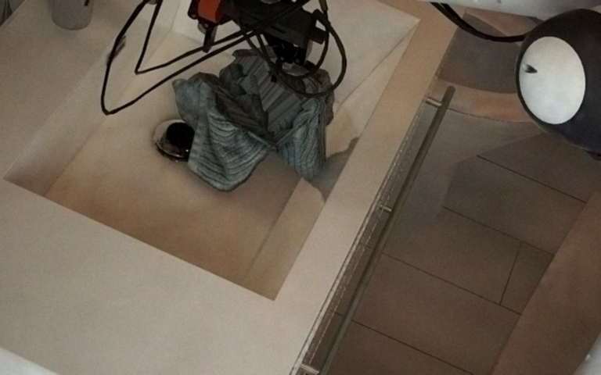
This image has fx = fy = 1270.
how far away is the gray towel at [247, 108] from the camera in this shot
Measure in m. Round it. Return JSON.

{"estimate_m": 1.6}

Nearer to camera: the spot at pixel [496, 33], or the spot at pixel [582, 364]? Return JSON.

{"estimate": "spot at pixel [582, 364]"}

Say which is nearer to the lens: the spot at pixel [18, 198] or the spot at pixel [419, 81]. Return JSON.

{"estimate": "spot at pixel [18, 198]"}

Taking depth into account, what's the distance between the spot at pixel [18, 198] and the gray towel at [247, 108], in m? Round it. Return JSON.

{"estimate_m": 0.4}

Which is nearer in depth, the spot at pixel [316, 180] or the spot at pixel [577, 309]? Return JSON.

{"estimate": "spot at pixel [316, 180]"}

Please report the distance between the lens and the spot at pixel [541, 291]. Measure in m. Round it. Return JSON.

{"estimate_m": 2.7}

